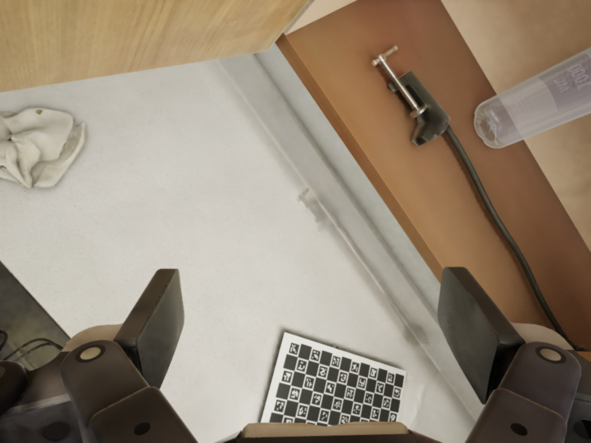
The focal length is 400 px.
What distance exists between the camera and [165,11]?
0.908 feet

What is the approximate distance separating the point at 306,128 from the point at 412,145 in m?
0.49

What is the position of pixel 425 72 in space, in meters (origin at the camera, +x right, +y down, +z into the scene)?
(0.175, -0.201, 0.539)

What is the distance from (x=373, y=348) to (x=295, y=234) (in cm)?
36.3

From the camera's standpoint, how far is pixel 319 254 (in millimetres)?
1015

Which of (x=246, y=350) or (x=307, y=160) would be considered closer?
(x=246, y=350)

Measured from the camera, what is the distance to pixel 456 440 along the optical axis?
1.12 metres

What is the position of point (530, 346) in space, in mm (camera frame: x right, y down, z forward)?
(53, 28, 89)

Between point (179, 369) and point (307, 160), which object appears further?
point (307, 160)

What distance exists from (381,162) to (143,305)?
0.38 m

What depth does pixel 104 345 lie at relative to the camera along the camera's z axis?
8.9 cm

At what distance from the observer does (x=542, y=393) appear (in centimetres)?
7.7

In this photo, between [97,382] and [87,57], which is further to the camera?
[87,57]

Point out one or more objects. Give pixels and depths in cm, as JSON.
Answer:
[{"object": "water bottle", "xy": [504, 119], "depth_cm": 53.1}, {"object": "black gooseneck clamp", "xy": [427, 123], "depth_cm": 48.1}, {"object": "crumpled white cloth", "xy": [22, 151], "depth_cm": 67.4}]

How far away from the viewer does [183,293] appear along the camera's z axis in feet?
2.66

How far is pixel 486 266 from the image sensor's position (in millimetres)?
515

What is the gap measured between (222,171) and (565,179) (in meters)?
0.67

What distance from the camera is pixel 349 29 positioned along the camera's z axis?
0.47 metres
